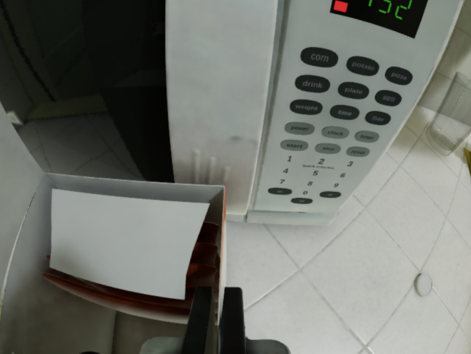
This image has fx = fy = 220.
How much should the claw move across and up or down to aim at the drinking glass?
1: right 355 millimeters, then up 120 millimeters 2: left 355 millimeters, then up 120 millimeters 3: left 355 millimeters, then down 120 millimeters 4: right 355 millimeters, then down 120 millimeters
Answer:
1
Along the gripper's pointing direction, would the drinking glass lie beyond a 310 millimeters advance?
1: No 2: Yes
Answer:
1
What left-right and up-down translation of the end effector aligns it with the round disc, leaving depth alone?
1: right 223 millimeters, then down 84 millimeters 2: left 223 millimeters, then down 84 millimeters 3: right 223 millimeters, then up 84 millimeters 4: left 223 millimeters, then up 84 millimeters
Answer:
1
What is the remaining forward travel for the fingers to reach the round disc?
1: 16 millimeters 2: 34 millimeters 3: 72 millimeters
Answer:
3
